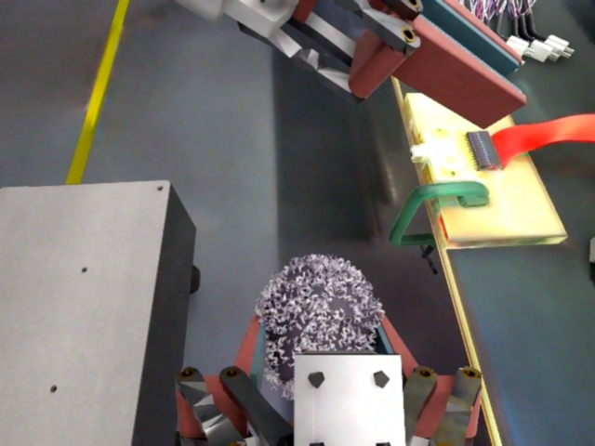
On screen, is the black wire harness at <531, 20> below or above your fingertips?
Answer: above
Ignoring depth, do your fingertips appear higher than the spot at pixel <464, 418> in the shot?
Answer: yes
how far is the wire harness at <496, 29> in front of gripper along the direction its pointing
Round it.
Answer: approx. 7 inches
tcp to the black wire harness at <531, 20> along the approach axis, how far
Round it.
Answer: approx. 7 inches
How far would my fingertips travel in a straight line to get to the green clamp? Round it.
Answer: approx. 5 inches
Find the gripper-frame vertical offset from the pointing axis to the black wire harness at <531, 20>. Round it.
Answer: up: 9 inches
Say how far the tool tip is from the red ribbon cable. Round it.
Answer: approx. 8 inches
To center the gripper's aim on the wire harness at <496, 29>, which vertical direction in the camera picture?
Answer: up
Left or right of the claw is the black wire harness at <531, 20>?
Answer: right
